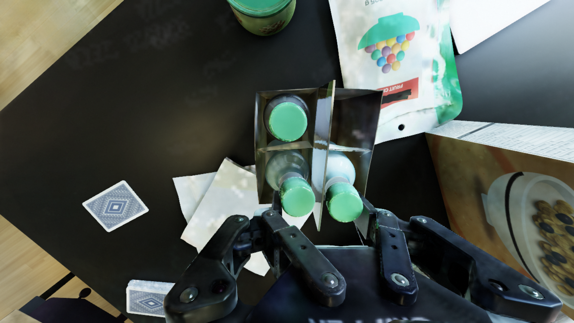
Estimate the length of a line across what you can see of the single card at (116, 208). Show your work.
Real size ≈ 6.5 cm
Opposite edges: (105, 189), (125, 223)
Size in the image = √((125 − 105)² + (223 − 189)²) = 39 px
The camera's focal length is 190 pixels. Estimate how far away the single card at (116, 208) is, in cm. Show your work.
Depth = focal length × real size ÷ size in the image = 190 × 6.5 ÷ 39 = 31.7 cm
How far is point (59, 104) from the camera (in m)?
0.27
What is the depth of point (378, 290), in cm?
7.1
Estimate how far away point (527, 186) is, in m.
0.18
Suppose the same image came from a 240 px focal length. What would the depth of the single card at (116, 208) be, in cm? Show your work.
Depth = focal length × real size ÷ size in the image = 240 × 6.5 ÷ 39 = 40.0 cm
